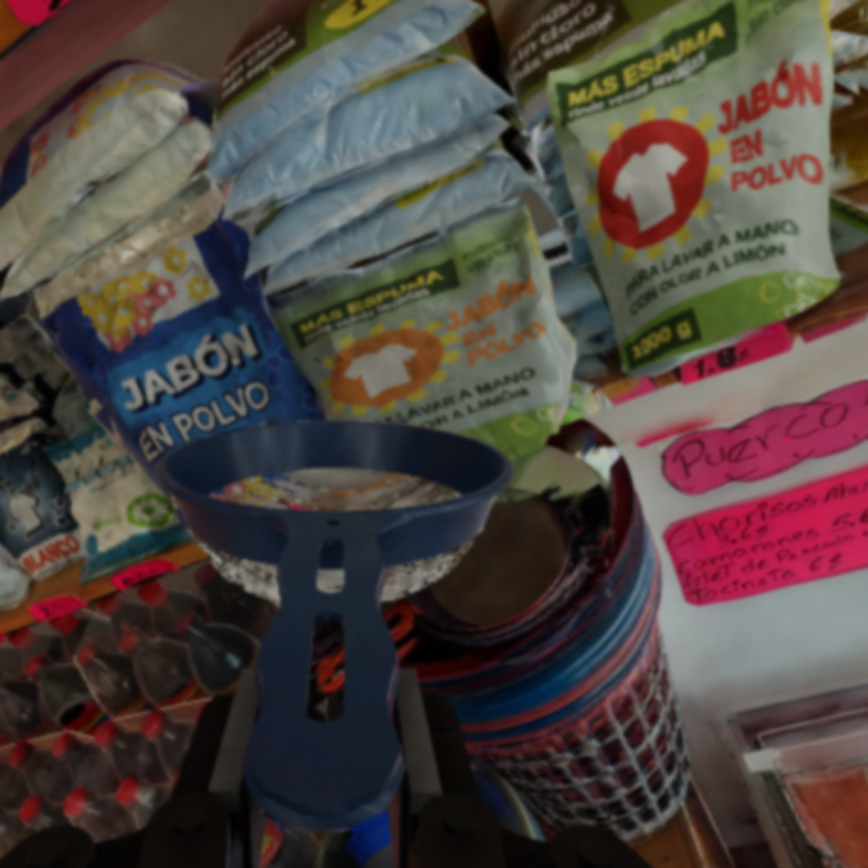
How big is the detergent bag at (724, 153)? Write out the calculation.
Physical size ~ 18.6 cm
Endpoints: (679, 4), (776, 321)
Size in the image = sqrt((776 - 679)**2 + (321 - 4)**2) = 332 px
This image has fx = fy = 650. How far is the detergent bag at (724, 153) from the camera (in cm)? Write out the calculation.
Depth = focal length * physical size / size in the image = 650 * 18.6 / 332 = 36.4 cm
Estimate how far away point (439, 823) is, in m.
0.096
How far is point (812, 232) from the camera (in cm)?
37.9
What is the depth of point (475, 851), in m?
0.091
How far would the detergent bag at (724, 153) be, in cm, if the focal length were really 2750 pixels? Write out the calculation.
Depth = focal length * physical size / size in the image = 2750 * 18.6 / 332 = 154.1 cm
